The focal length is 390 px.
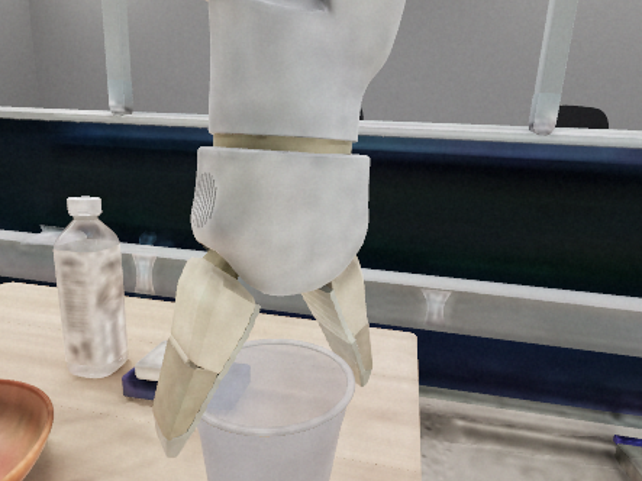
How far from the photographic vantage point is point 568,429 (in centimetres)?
110.9

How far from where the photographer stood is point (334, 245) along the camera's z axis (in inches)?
7.87

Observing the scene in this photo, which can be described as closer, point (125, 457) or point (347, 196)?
point (347, 196)

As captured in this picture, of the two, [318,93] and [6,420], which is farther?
[6,420]

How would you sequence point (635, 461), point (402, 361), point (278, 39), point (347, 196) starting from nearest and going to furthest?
1. point (278, 39)
2. point (347, 196)
3. point (402, 361)
4. point (635, 461)

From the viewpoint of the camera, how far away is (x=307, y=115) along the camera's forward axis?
0.179 meters

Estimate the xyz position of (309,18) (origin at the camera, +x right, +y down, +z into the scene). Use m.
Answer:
(-0.005, -0.096, 0.170)

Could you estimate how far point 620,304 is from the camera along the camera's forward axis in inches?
35.65

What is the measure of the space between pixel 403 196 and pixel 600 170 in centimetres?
52.2

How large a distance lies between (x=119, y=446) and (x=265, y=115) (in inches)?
14.58

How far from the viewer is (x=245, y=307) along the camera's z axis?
7.76 inches

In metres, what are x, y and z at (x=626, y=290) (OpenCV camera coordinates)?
(0.862, 0.141, 1.074)

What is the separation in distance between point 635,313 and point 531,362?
0.365 metres

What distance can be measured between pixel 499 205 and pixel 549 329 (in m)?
0.362

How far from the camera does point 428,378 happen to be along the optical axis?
124.5cm

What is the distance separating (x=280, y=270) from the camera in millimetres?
190

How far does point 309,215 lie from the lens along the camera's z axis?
0.188 metres
